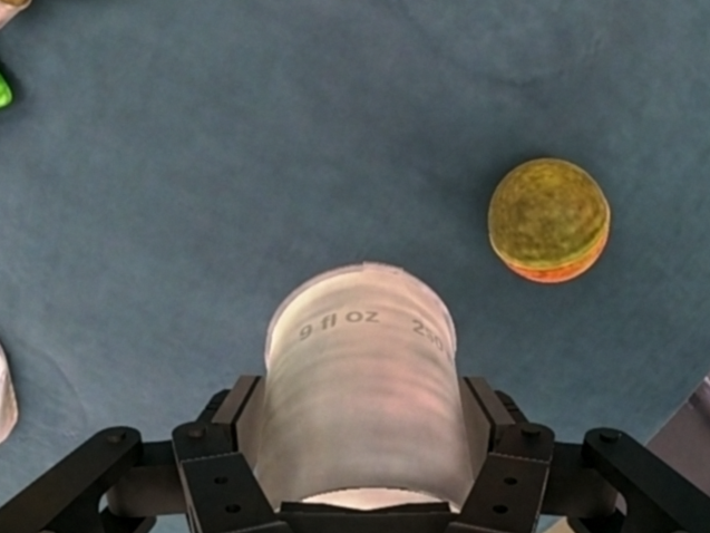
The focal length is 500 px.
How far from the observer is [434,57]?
0.650ft

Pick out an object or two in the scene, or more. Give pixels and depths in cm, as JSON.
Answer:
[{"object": "small orange green ball", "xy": [538, 205], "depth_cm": 17.8}]

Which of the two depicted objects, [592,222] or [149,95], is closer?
[592,222]

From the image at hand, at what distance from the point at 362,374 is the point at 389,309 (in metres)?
0.028

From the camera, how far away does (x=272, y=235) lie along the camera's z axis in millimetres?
235

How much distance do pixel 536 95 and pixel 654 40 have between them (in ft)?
0.226

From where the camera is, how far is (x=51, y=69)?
198mm

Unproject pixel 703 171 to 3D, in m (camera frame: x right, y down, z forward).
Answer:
(0.184, -0.051, 0.214)

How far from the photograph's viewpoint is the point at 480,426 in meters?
0.121

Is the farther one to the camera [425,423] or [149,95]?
[149,95]

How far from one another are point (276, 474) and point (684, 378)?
29.2 cm

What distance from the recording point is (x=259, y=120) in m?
0.211

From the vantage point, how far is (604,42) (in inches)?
7.51

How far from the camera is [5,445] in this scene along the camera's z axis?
316mm

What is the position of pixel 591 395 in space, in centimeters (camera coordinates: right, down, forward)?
(14.7, 7.9, 27.7)

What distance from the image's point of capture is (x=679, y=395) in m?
0.279

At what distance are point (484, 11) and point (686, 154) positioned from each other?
0.127 metres

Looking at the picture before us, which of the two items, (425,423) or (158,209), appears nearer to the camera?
(425,423)
